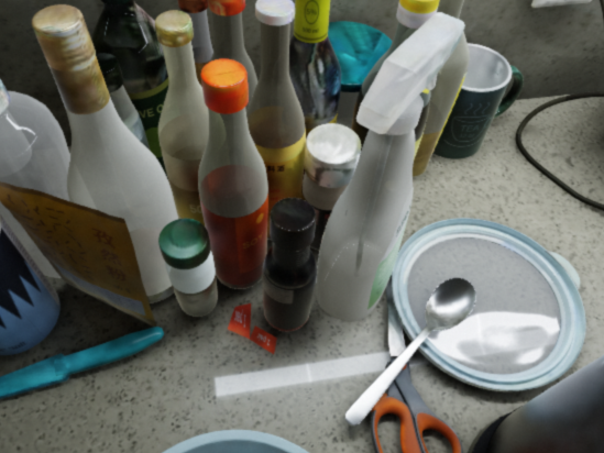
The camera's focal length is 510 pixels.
**Check whether the distance from the camera to the yellow-brown packet at [88, 239] is below 60 centimeters. (yes/no)**
Yes

**How far from the blue grey round lid at [535, 289] is the surface at [431, 211] in centimeters?**
13.5 centimeters

**I want to know how far the blue grey round lid at [535, 289] is from the camera. (in centimeters)**
53.2 centimeters

**depth from camera for the translucent spray bottle at [347, 254]
(in centimeters)**
41.0 centimeters

**How far is it from the translucent spray bottle at [347, 254] over to the yellow-brown packet at [88, 239] in centimeters?**
20.5 centimeters

